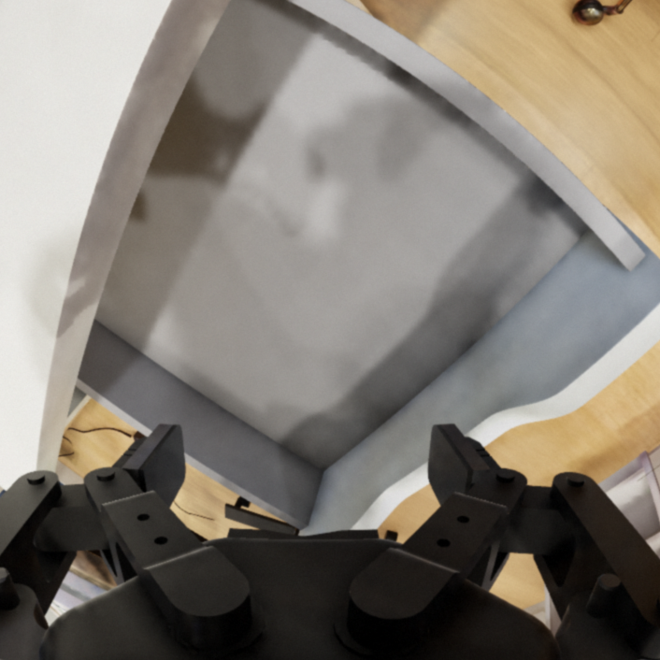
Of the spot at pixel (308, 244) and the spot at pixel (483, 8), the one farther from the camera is the spot at pixel (483, 8).
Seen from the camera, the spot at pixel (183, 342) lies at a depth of three hundred thirty-seven millimetres.
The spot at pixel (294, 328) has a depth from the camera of three hundred six millimetres.
